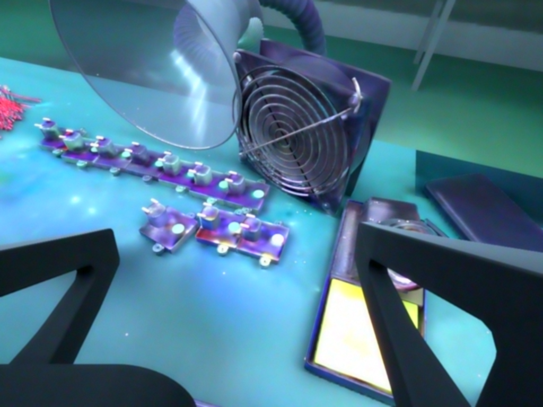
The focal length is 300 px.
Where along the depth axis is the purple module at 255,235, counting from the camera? Roughly 9.6 inches
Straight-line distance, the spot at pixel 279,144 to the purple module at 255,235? Roughly 3.3 inches
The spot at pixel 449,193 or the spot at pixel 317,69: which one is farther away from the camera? The spot at pixel 449,193
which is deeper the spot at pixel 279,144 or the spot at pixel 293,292 The spot at pixel 279,144
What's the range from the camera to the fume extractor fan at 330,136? Roughly 9.5 inches
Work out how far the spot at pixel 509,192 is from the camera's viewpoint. Roughly 12.4 inches
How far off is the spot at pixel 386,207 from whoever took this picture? Roughly 9.7 inches
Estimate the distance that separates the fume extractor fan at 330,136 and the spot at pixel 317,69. Roughly 2.0 inches
